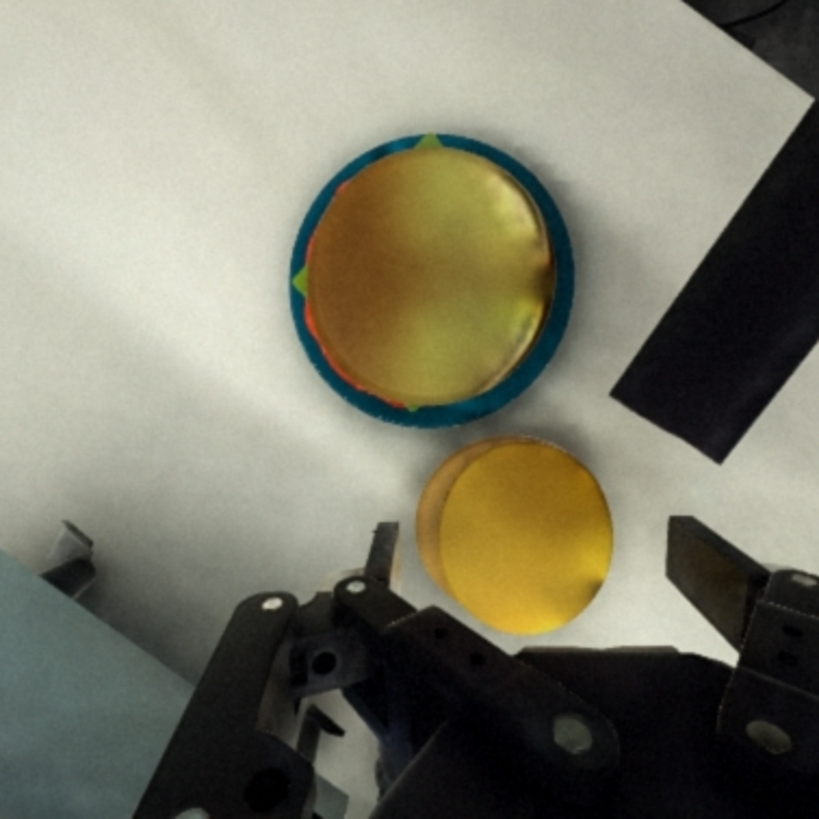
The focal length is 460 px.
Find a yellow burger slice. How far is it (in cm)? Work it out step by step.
Position in the image: (531, 521)
Edges: (438, 537), (612, 537)
Size in pixels = 612 - 438 = 174 px
Real size: about 5.9 cm
Depth = focal length * real size / size in pixels = 460 * 5.9 / 174 = 15.6 cm
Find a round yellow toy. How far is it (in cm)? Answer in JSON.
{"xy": [432, 499], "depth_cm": 16.3}
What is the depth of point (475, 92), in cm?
15.6
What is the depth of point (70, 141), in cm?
17.0
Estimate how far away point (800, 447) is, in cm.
16.9
